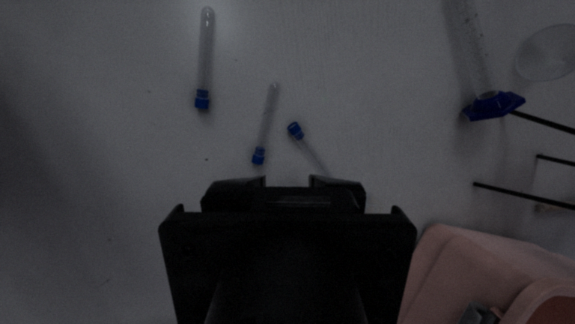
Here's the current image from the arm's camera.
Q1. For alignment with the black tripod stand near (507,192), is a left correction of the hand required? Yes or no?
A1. no

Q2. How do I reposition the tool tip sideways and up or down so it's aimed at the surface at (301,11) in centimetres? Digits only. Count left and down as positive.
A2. -1.3, -13.7

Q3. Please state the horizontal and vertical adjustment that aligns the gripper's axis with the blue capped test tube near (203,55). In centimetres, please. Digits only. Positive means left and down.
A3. 7.3, -9.7

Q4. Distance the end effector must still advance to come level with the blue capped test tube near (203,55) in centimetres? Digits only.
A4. 5.2

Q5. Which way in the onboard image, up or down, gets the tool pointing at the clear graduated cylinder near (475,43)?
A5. up

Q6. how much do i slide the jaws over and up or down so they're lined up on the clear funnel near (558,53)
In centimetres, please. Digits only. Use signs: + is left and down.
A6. -32.9, -10.3

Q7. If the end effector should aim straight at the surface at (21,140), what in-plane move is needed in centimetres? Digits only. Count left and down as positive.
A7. 23.0, -2.9

